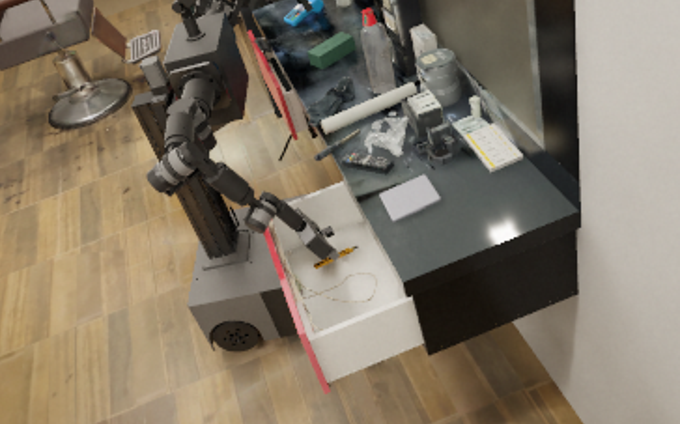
**Question:** Estimate the distance between the camera and the green rectangular block at (331, 45). Roughly is fine.
**Answer:** roughly 8 feet

**Question:** If I'm looking through this camera, how far away is pixel (148, 109)? Roughly is fine.
**Answer:** roughly 8 feet

**Question:** Is the white square slab at (423, 191) nearer to the point the photo was taken from than the clear bottle at (374, 38)? Answer yes or no.
**Answer:** yes

**Question:** How much more distant than the round jar at (443, 84) is pixel (269, 40)? Roughly is fine.
**Answer:** roughly 2 feet

**Question:** What depth would a depth sensor at the camera report for pixel (320, 92)? Roughly is fine.
**Answer:** roughly 8 feet

**Question:** What's the camera's distance to pixel (193, 70)? Roughly is fine.
**Answer:** roughly 7 feet

**Question:** Is pixel (234, 88) less than 17 feet away from where the picture was taken? Answer yes or no.
**Answer:** yes

